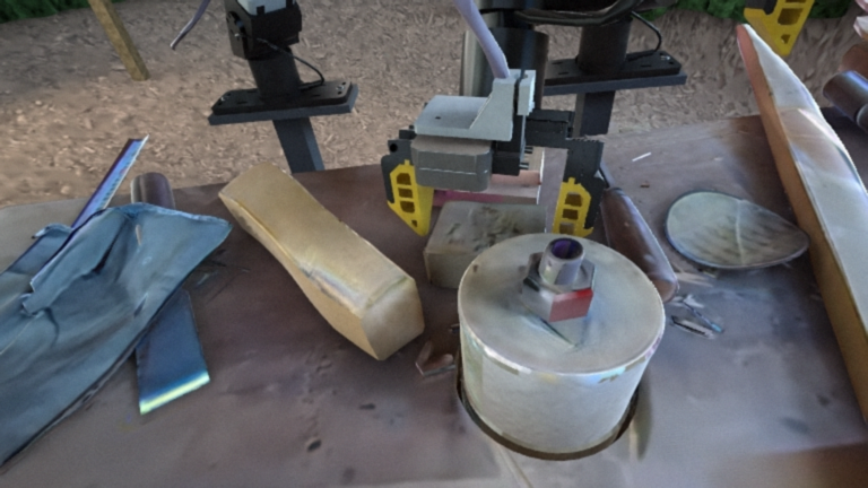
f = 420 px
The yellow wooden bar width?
I'd say 2.3 inches.
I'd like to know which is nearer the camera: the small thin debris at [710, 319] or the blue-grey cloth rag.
The small thin debris is closer.
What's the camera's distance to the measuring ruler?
Somewhere near 18.5 inches.
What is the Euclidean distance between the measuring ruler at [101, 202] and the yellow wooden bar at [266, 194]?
Somewhere around 10.2 inches.
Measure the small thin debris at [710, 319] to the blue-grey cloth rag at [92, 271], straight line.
roughly 19.1 inches
